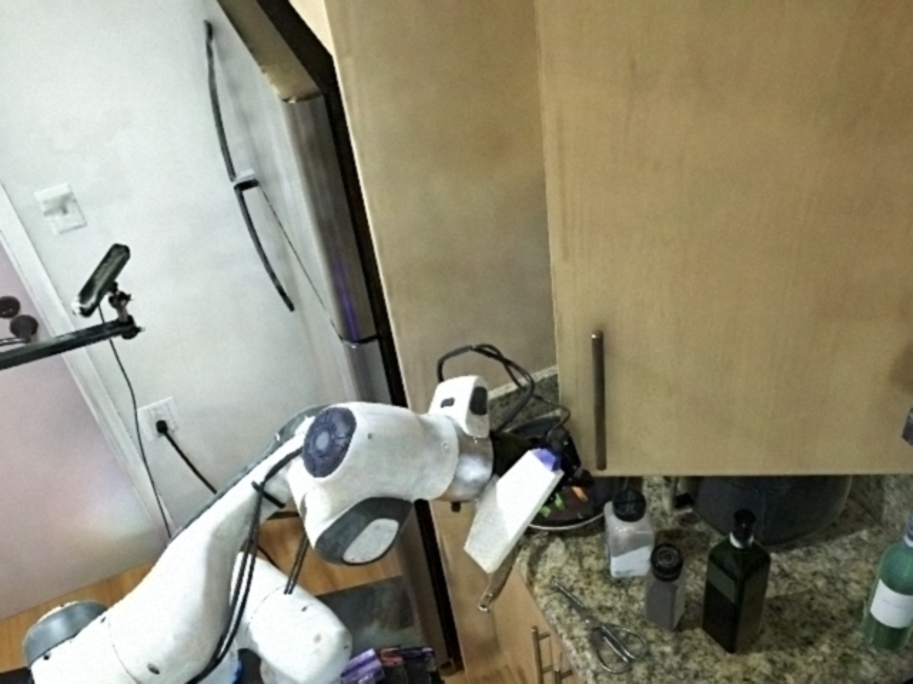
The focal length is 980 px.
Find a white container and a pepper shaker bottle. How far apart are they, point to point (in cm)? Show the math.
White container: at (634, 522), depth ≈ 163.8 cm
Pepper shaker bottle: at (656, 612), depth ≈ 162.1 cm
Offset in the image plane ≈ 15.0 cm
Depth offset = 163.8 − 162.1 = 1.7 cm
Straight-line distance = √(offset in the image plane² + depth offset²) = √(15.0² + 1.7²) = 15.1 cm
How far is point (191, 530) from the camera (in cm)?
103.6
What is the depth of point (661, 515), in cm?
181.8
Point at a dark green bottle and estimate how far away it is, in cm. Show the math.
Position in the image: (745, 560)
Edge pixels: (704, 590), (766, 598)
Apparent size = √((766 − 704)² + (598 − 590)²) = 63 px
Actual size ≈ 9.4 cm
Distance = focal length × actual size / apparent size = 980 × 9.4 / 63 = 146.2 cm
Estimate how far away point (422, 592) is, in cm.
232.7
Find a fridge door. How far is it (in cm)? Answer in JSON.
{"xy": [303, 143], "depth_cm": 149.5}
